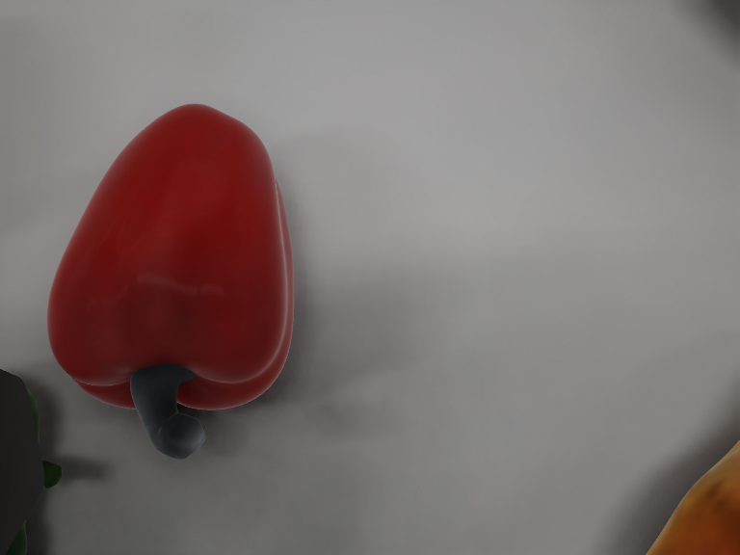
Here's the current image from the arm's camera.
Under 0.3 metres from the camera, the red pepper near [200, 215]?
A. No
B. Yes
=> B
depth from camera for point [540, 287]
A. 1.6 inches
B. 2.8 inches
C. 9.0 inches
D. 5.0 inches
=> C
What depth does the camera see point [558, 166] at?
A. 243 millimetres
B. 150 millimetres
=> A
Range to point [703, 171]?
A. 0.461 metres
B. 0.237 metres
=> B
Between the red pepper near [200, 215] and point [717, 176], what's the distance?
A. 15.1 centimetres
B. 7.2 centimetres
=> A
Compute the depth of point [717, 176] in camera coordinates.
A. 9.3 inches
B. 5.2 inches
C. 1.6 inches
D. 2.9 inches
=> A
